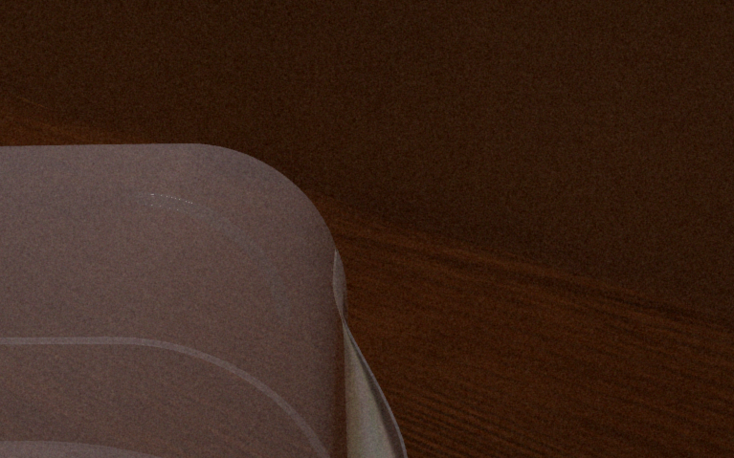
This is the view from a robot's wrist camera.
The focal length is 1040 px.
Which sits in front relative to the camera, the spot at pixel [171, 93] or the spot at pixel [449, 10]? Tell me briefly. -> The spot at pixel [449, 10] is closer.
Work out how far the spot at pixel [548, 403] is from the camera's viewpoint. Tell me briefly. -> Estimated at 285 mm.
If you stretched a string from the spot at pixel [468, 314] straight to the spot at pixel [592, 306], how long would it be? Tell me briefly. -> About 40 mm, straight-line.
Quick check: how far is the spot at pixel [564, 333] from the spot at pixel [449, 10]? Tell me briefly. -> I'd say 112 mm.
